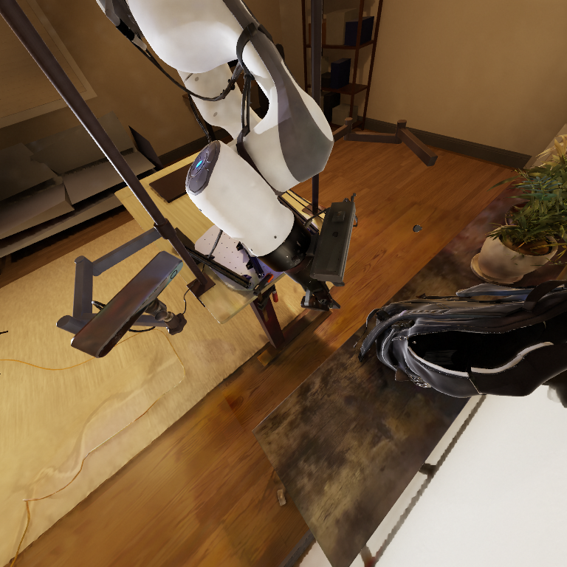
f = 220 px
Query: i need the depth for the beige plant pot seen at column 492, row 253
I need it in millimeters. Return JSON.
Result: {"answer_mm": 758}
Query: Could you check if pixel column 284, row 215 is closer to the camera than 700 millimetres? Return JSON.
Result: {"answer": true}
Query: Along the viewing direction, how far away is the black backpack seen at column 513, row 332 (millimeters)? Return JSON.
Result: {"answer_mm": 610}
Query: between pixel column 544, row 337 and the green potted palm plant seen at column 540, row 222 which is further from camera
Return JSON.
Result: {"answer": "green potted palm plant seen at column 540, row 222"}
Query: Is pixel column 167, row 289 at less than 3000 millimetres from the camera? Return JSON.
Result: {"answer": true}
